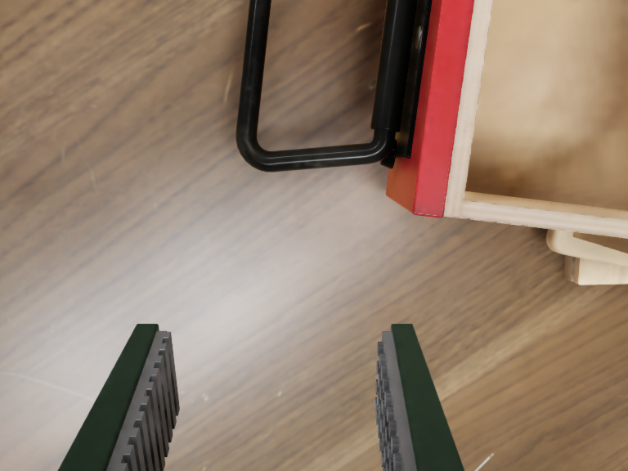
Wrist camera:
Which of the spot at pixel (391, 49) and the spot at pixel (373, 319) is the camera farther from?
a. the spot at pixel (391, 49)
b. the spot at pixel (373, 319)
b. the spot at pixel (373, 319)

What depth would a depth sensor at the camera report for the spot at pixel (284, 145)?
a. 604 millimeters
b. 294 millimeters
b. 294 millimeters

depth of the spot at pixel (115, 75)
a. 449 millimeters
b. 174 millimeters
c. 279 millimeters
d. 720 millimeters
c. 279 millimeters

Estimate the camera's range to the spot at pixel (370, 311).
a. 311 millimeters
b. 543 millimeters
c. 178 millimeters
a. 311 millimeters

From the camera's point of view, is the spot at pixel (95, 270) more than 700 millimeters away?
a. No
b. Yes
a. No

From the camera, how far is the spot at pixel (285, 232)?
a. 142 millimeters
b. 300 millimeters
b. 300 millimeters

